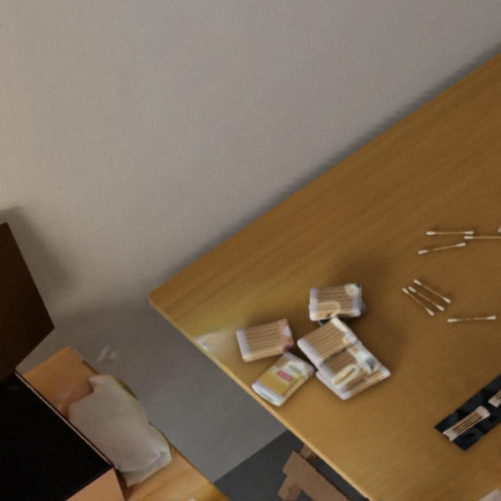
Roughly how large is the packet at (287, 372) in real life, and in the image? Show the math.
True size ≈ 7.8 cm
Edge pixels: (263, 397), (301, 359)
Size in the image = √((301 - 263)² + (397 - 359)²) = 54 px
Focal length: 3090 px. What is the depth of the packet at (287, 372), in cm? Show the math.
Depth = focal length × true size / size in the image = 3090 × 7.8 / 54 = 446.3 cm
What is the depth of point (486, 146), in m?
4.56
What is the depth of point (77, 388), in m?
4.36
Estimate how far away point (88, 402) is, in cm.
432.1
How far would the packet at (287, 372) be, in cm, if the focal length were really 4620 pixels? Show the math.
Depth = focal length × true size / size in the image = 4620 × 7.8 / 54 = 667.3 cm
